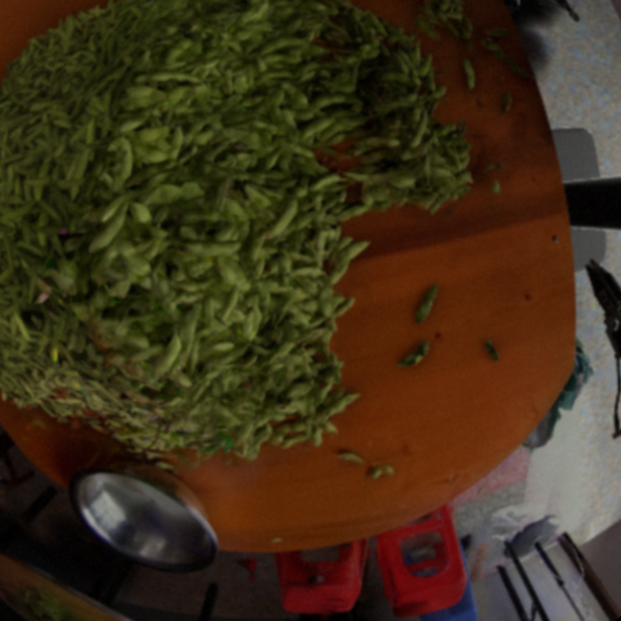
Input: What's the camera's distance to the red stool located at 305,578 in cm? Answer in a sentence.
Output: From where the picture was taken, the red stool located at 305,578 is about 102.5 cm away.
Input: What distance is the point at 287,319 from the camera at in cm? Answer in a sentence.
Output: The photo places the point at 287,319 at a depth of 38.8 cm.
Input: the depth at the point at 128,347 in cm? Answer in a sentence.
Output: The photo places the point at 128,347 at a depth of 27.4 cm.
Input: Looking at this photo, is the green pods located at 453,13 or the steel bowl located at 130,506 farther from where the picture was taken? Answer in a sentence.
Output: In terms of distance to the camera, between the green pods located at 453,13 and the steel bowl located at 130,506 the larger belongs to the steel bowl.
